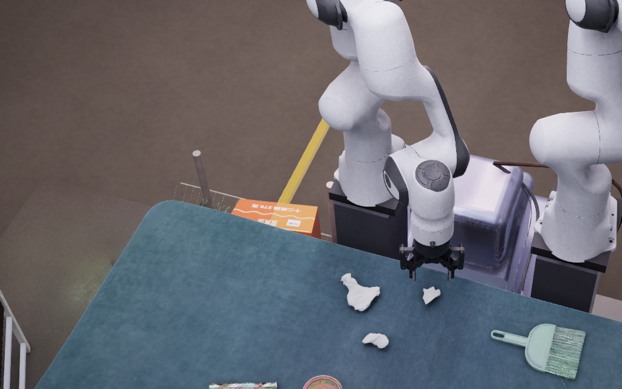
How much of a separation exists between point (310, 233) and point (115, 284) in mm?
519

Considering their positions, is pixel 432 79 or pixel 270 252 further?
pixel 270 252

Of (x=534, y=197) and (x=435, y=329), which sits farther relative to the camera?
(x=534, y=197)

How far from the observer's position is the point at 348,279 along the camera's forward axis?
7.633ft

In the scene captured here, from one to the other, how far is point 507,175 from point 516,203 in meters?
0.072

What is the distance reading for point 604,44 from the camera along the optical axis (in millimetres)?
1987

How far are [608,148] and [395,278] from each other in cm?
57.1

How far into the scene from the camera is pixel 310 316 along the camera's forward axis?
2317mm

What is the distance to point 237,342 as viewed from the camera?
2.288 metres

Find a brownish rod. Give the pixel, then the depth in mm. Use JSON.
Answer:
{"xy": [203, 180], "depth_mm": 2919}

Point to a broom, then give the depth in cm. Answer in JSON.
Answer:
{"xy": [565, 357], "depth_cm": 219.2}

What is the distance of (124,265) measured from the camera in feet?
8.044

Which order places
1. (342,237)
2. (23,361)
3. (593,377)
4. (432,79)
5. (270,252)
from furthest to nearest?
(23,361) → (342,237) → (270,252) → (593,377) → (432,79)

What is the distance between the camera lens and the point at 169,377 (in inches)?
88.29

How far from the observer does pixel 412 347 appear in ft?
7.363

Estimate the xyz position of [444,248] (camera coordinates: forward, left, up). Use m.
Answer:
(2.148, -0.276, -0.112)

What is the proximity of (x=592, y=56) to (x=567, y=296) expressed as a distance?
66.7 cm

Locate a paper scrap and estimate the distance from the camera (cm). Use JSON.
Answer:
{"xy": [362, 294], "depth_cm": 231.3}

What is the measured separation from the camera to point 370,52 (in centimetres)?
193.7

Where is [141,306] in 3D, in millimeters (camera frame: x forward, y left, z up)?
(2372, 388, -255)
